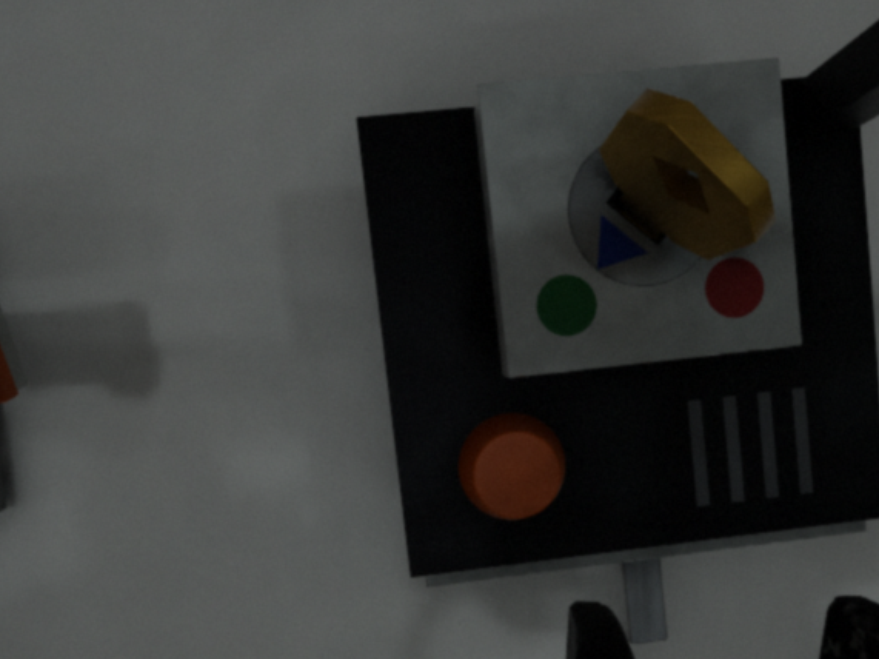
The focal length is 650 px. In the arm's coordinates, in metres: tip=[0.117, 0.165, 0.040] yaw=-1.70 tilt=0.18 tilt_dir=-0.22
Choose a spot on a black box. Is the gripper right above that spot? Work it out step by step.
Black box: at (493, 325)
Going straight down, the gripper lands at: (642, 568)
Error right in the picture ≈ -0.039 m
Error up in the picture ≈ 0.057 m
Picture right, in the arm's axes = (cos(yaw), sin(yaw)) = (cos(-1.70), sin(-1.70)) = (-0.129, -0.992)
Picture up, in the arm's axes = (-sin(yaw), cos(yaw)) = (0.992, -0.129)
Move = error right · picture right + error up · picture up = -0.039 · (-0.129, -0.992) + 0.057 · (0.992, -0.129) = (0.062, 0.031) m
Goal = tip + move = (0.117, 0.165) + (0.062, 0.031) = (0.179, 0.196) m
Distance to move = √(0.062² + 0.031²) = 0.069 m
Lined up (within 0.02 m)? 0.069 ≥ 0.02, so no
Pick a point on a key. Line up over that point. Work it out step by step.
Key: at (665, 200)
Going straight down, the gripper lands at: (642, 568)
Error right in the picture ≈ -0.011 m (measured parallel to the ground, though from here the point appears right of the landing spot)
Error up in the picture ≈ 0.078 m
Picture right, in the arm's axes = (cos(yaw), sin(yaw)) = (cos(-1.70), sin(-1.70)) = (-0.129, -0.992)
Picture up, in the arm's axes = (-sin(yaw), cos(yaw)) = (0.992, -0.129)
Move = error right · picture right + error up · picture up = -0.011 · (-0.129, -0.992) + 0.078 · (0.992, -0.129) = (0.079, 0.001) m
Goal = tip + move = (0.117, 0.165) + (0.079, 0.001) = (0.196, 0.166) m
Distance to move = √(0.079² + 0.001²) = 0.079 m
Already lined up (within 0.02 m)? 0.079 ≥ 0.02, so no
